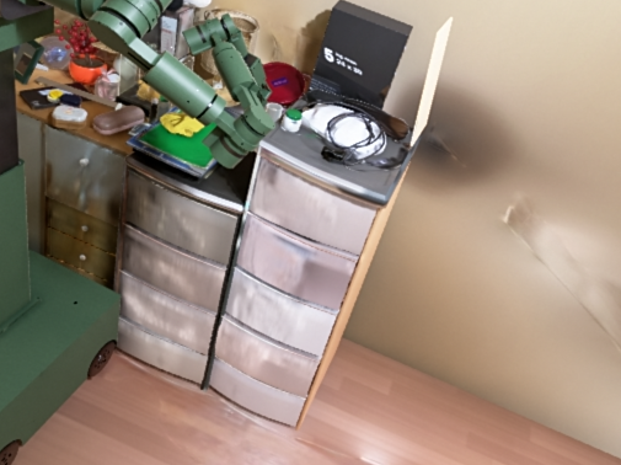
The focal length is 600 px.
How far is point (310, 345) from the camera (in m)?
1.850
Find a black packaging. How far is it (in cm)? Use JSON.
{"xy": [359, 43], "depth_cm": 172.5}
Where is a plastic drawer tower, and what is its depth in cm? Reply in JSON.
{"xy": [303, 215], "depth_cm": 161.7}
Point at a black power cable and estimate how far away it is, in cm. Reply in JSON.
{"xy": [337, 154], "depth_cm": 158.5}
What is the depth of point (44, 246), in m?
2.069
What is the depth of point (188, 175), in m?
1.706
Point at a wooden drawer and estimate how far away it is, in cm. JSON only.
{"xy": [68, 245], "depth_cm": 204.9}
